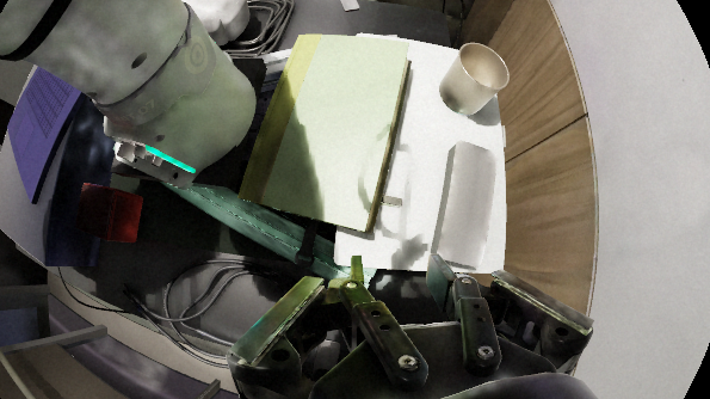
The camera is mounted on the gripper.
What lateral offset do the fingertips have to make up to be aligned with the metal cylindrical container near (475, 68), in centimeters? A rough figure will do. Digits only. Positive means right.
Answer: 13
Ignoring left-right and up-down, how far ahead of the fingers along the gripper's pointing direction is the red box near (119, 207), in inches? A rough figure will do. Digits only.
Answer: 5
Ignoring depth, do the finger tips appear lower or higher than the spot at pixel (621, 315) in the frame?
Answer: Higher.
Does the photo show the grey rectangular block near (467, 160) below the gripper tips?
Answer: Nope.
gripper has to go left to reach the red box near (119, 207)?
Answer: Yep.
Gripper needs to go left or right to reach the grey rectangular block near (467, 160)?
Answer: right
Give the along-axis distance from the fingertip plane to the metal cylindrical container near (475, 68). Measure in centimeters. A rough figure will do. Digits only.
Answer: 15
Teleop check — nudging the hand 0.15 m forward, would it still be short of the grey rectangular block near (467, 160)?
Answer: Nope.
